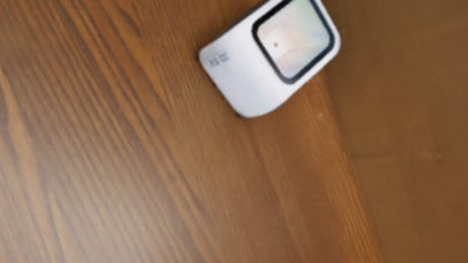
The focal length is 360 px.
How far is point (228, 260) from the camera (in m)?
0.376
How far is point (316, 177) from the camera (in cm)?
47.8
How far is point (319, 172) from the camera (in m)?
0.483
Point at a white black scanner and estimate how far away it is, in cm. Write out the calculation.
Location: (284, 62)
Endpoints: (220, 89), (326, 10)
Apparent size = √((326 − 220)² + (89 − 10)²) = 132 px
True size ≈ 13.9 cm
Distance = focal length × true size / apparent size = 360 × 13.9 / 132 = 37.9 cm
